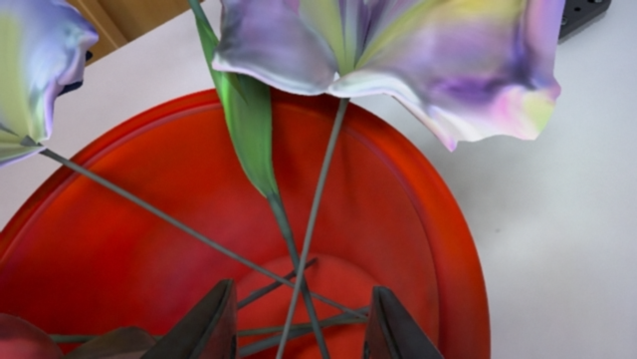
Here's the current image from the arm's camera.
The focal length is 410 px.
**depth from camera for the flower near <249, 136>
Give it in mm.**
182

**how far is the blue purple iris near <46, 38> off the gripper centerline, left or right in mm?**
116 to the left

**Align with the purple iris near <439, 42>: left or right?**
right

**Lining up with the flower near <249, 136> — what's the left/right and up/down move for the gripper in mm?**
27 to the left and 1 up

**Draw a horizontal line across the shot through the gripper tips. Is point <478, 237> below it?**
no

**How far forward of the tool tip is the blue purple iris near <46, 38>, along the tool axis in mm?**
116

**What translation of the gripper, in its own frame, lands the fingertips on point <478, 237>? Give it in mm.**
116 to the right, 104 down and 162 forward

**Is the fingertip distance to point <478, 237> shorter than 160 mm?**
no

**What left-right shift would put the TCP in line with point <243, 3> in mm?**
24 to the left

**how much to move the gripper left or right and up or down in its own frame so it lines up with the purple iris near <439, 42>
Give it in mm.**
41 to the right and 48 up

